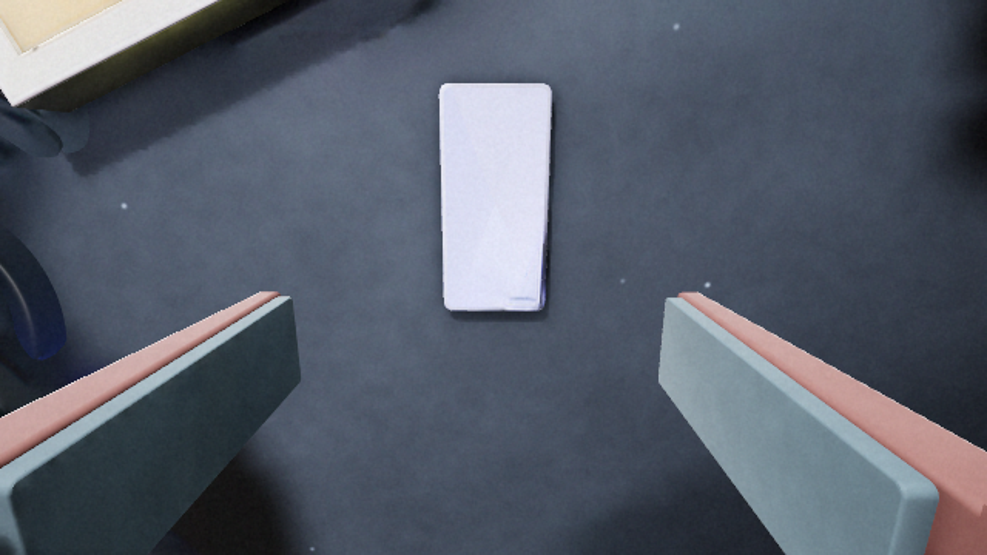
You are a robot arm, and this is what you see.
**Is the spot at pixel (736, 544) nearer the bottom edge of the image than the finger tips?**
Yes.

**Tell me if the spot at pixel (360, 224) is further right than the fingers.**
no

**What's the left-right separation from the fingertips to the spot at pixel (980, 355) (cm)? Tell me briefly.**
It comes to 36.7 cm to the right.

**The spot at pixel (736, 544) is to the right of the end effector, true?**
yes

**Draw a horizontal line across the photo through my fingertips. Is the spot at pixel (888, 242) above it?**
Yes.

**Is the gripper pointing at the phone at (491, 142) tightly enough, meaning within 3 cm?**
no

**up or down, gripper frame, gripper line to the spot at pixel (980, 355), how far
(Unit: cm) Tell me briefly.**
Roughly 10.4 cm down.

